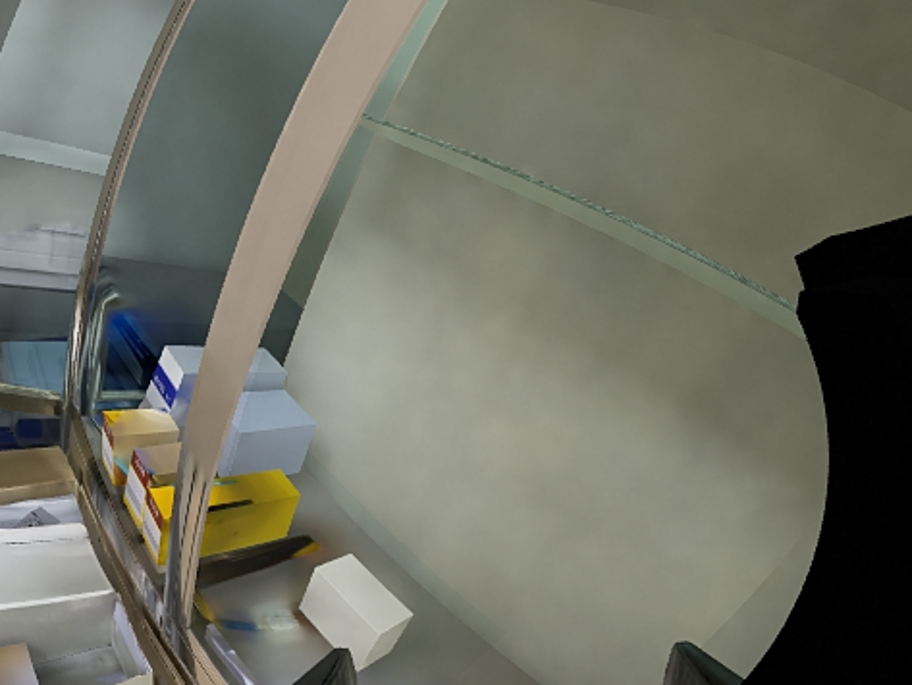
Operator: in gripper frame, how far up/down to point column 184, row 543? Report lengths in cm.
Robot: Down by 16.7 centimetres.
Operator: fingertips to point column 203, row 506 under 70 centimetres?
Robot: Yes.
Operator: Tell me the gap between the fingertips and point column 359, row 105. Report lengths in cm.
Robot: approx 28.2 centimetres
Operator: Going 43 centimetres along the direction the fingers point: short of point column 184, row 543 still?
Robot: No.
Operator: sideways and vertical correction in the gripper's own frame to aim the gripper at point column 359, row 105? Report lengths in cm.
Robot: Left by 7.9 centimetres, up by 16.9 centimetres.
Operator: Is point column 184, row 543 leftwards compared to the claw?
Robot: Yes.
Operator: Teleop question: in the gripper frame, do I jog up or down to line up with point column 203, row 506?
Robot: Down.
